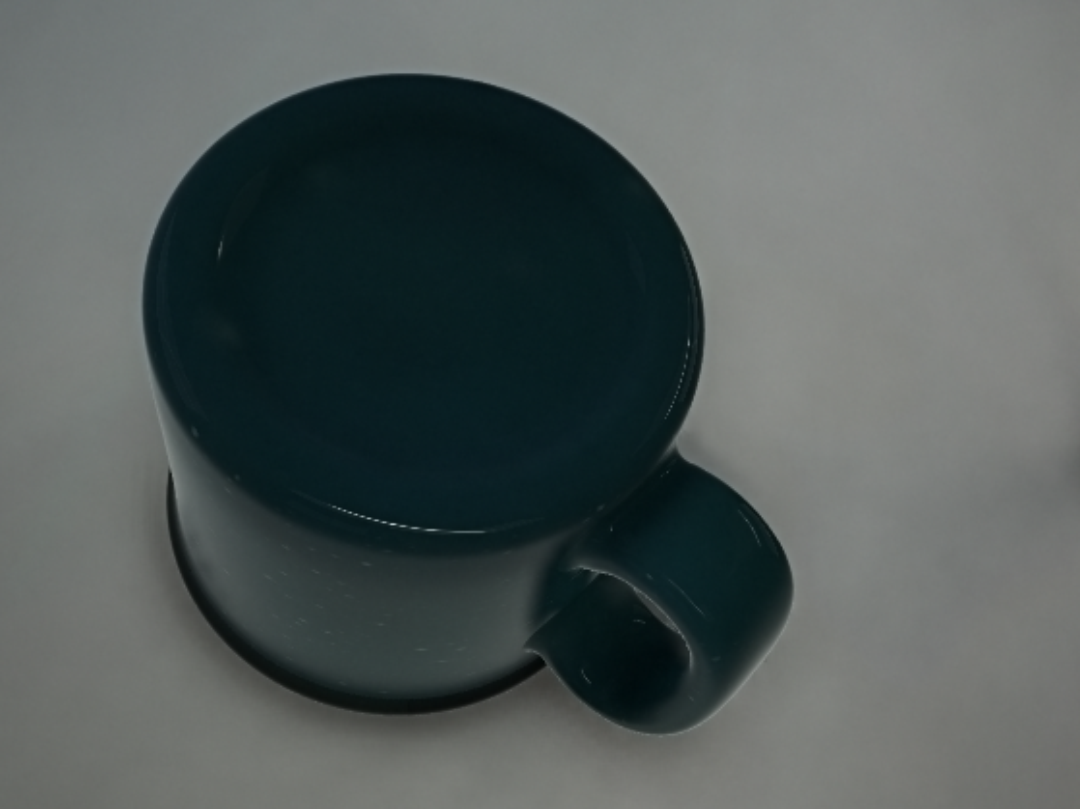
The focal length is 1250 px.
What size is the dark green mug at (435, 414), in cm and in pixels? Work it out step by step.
Actual span ≈ 12.9 cm
Edges: (330, 82), (521, 685)
Span in the image = √((521 - 330)² + (685 - 82)²) = 633 px
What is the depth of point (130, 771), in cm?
25.2
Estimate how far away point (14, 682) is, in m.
0.255
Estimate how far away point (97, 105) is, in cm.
32.1
